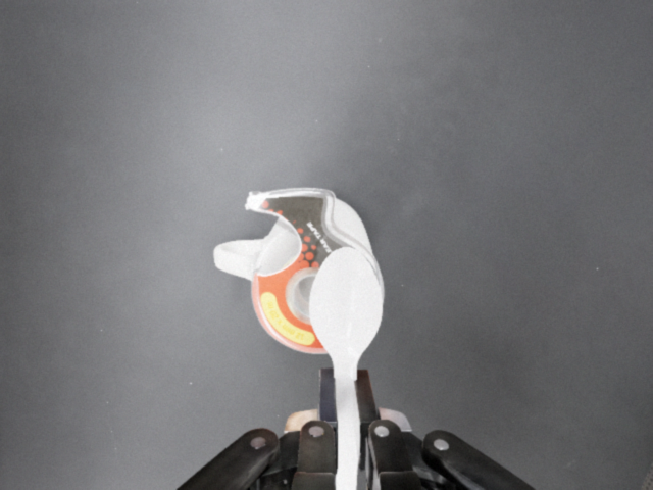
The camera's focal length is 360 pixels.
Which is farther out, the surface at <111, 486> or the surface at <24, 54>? the surface at <111, 486>
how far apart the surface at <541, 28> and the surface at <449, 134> roughly 10.8 centimetres
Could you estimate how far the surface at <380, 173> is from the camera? roughly 31.7 centimetres
